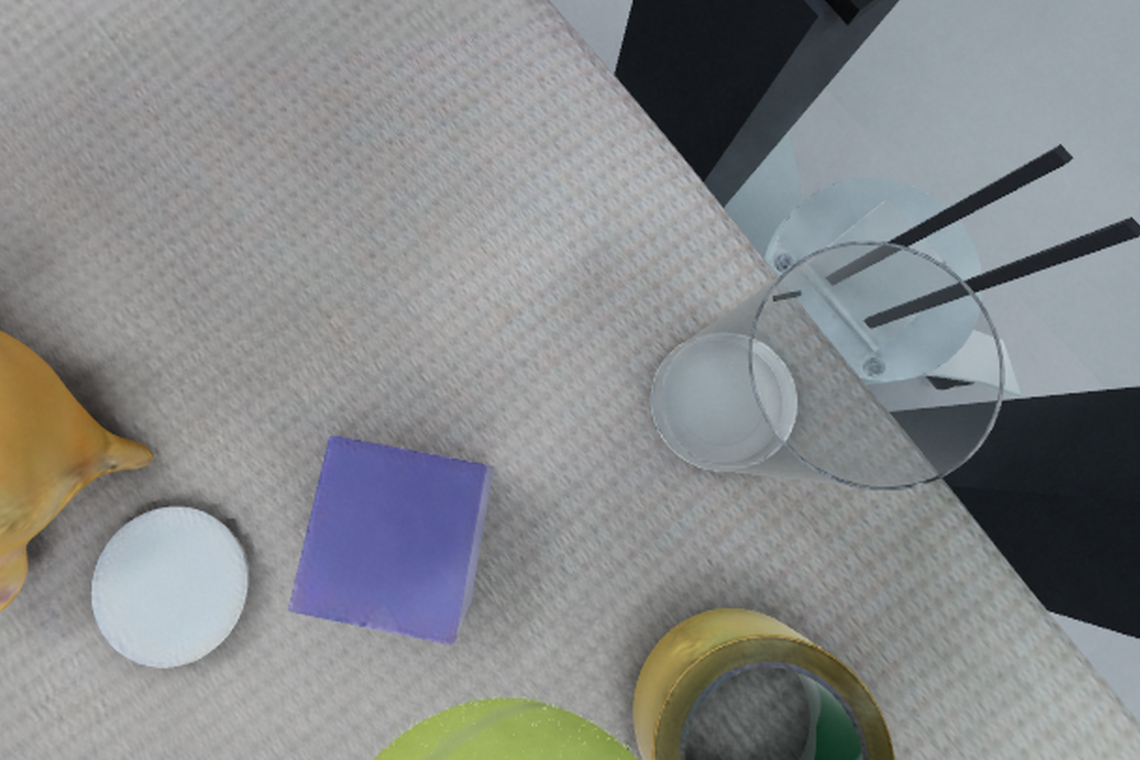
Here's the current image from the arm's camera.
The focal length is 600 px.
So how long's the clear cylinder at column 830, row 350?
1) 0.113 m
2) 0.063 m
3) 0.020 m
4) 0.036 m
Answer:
1
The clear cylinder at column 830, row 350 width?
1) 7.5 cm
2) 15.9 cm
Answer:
1
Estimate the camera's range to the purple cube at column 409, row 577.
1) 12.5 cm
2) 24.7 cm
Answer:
2
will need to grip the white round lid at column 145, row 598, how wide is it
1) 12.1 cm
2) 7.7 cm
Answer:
2
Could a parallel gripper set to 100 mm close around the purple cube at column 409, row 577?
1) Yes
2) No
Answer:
1
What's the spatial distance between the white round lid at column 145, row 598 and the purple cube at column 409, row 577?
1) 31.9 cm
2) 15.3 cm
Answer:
2
